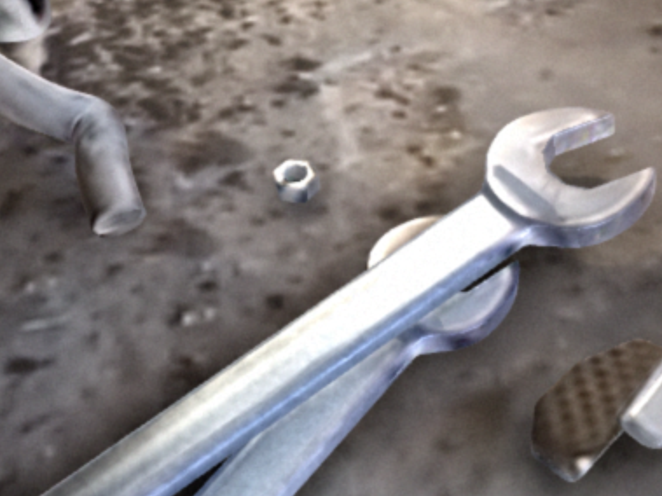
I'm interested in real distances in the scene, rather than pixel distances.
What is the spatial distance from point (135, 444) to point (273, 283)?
0.053 metres

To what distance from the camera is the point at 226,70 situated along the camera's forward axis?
28.6 cm

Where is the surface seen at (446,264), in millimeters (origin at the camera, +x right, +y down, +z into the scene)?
(24, 3, 218)

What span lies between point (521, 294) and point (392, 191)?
4.3 cm

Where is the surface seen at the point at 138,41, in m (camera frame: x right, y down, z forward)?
(-0.054, -0.059, 0.297)

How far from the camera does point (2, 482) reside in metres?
0.207

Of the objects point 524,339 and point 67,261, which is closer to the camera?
point 524,339

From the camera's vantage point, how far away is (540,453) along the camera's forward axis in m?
0.197

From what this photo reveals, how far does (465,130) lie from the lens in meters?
0.265

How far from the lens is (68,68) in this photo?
0.951 ft

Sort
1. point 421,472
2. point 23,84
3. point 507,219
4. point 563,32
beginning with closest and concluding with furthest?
point 421,472 → point 507,219 → point 23,84 → point 563,32

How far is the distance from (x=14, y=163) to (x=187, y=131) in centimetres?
4.4

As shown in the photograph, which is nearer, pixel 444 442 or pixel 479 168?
pixel 444 442

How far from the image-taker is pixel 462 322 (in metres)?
0.216

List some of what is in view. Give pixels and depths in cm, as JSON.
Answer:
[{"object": "loose nut", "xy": [297, 170], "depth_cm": 25.3}]

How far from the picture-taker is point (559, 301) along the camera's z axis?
8.94 inches

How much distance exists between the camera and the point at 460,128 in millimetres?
265

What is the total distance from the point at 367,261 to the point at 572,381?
5.1 cm
